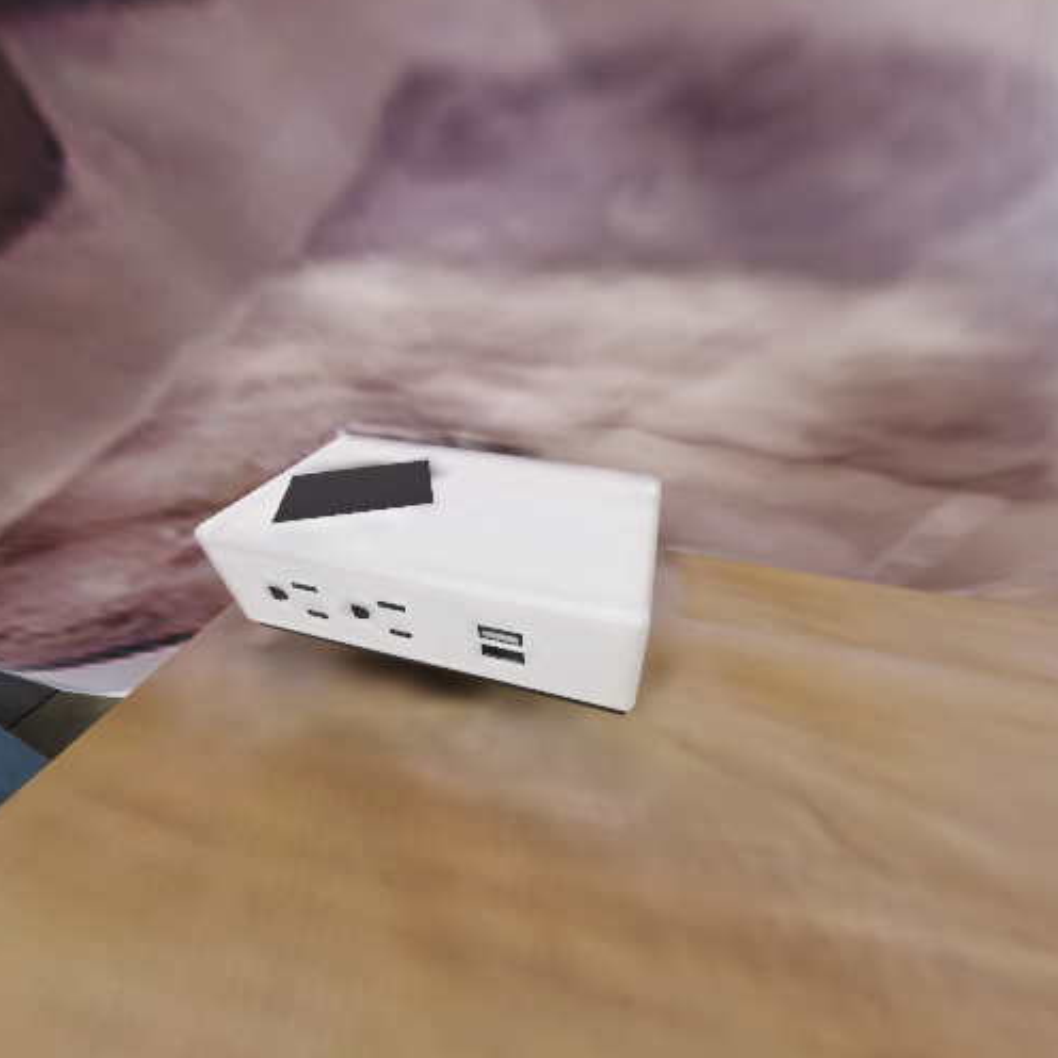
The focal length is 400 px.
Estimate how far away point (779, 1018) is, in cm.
7.7
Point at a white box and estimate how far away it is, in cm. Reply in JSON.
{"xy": [382, 574], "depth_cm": 10.9}
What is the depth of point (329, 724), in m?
0.120
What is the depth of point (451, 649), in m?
0.121
